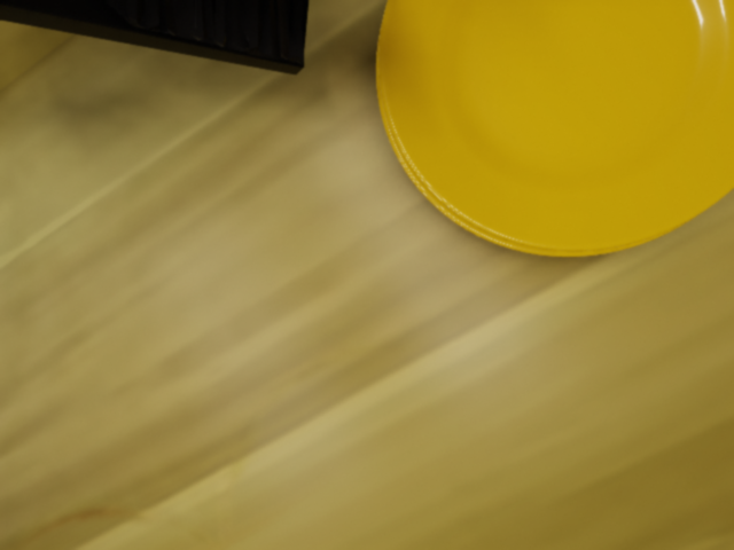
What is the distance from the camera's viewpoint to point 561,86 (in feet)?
0.539

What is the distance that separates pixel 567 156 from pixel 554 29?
48 millimetres

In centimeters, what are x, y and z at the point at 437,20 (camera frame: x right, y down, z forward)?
(2.7, -9.7, 16.5)

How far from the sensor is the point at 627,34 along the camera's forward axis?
16.0cm

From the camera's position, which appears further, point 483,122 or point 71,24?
point 483,122

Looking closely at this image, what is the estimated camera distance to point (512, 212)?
0.163 m

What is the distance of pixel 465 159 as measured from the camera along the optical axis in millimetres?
166

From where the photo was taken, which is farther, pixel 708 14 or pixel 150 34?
pixel 708 14

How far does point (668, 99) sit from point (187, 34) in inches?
6.48

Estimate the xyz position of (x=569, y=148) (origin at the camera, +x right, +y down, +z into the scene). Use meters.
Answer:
(0.077, -0.048, 0.165)

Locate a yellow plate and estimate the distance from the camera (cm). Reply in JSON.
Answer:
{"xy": [492, 238], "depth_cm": 16.5}

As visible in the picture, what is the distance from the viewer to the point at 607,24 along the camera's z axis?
161mm

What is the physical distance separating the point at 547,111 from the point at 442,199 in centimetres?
5.3

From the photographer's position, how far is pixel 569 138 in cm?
16.5

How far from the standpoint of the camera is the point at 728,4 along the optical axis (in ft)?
0.497

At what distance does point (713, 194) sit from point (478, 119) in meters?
0.086

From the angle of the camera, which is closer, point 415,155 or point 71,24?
point 71,24

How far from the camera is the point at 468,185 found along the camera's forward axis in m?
0.165
